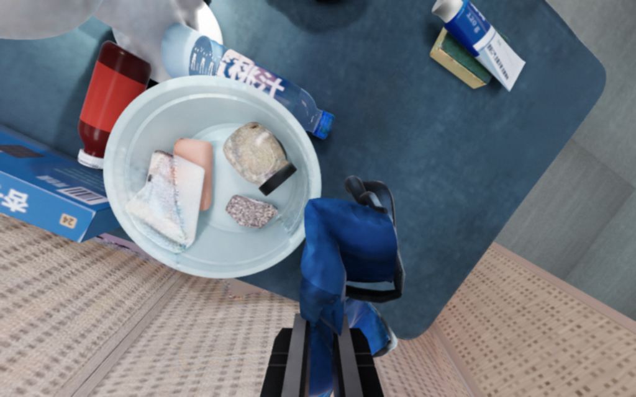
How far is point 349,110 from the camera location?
0.328 m

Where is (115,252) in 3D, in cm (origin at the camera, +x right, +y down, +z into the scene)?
(-53.3, 14.1, 49.6)

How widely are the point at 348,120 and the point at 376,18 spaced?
0.159 m

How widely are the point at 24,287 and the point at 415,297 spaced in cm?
76.5

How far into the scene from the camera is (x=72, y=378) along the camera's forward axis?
31.9cm

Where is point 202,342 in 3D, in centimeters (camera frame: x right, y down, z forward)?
(-23.7, 29.4, 38.6)

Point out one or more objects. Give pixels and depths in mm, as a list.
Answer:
- mottled beige jar (262, 162): 265 mm

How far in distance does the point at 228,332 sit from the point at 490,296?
994 mm

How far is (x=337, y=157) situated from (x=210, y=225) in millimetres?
256

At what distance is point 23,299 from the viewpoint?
33.2cm

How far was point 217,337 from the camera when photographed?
39.7cm

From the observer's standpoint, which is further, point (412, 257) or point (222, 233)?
point (412, 257)

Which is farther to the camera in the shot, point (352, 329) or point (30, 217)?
point (30, 217)

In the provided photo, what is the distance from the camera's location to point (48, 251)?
0.395 m

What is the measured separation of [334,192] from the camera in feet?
1.172

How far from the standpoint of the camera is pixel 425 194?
14.99 inches

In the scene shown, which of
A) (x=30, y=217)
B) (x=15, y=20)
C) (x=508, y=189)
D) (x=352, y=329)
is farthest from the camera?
(x=508, y=189)

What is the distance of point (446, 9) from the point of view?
0.269 metres
